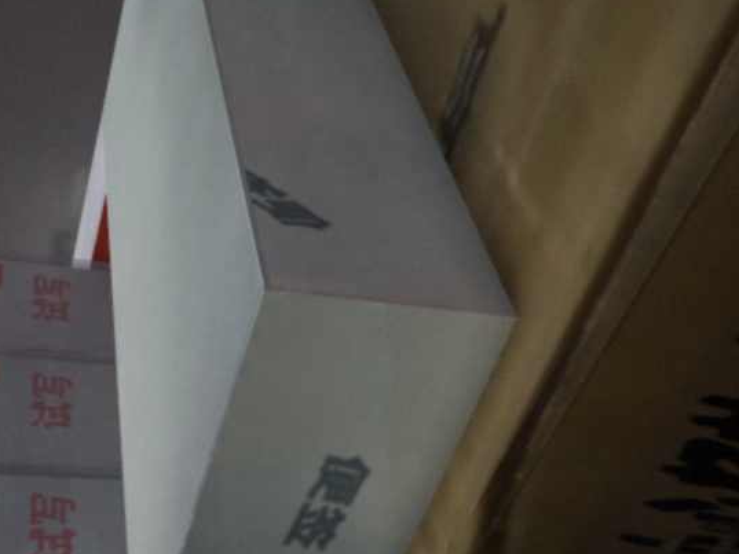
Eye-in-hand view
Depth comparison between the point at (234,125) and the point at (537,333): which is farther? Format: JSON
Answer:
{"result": "point at (234,125)"}
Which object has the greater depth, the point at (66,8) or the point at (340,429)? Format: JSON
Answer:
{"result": "point at (66,8)"}
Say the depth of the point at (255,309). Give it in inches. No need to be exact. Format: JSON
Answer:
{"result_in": 10}
